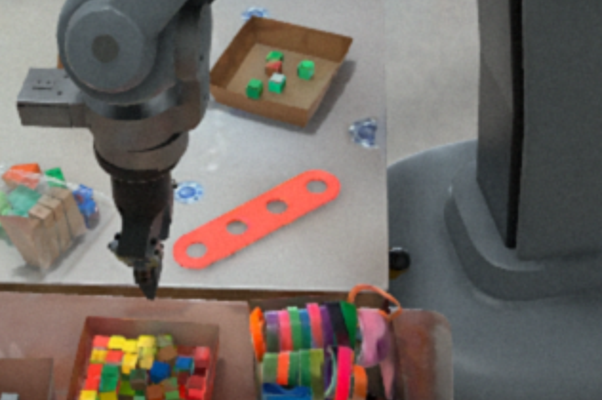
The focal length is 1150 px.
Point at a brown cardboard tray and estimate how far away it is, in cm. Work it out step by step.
Pixel: (292, 40)
Edge pixels: (221, 54), (331, 83)
Apparent size = √((331 - 221)² + (83 - 54)²) = 114 px
True size ≈ 13.2 cm
Depth = focal length · true size / apparent size = 1150 · 13.2 / 114 = 133.2 cm
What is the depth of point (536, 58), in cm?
135.5
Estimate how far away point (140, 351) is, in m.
1.07
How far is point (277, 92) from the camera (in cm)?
132.9
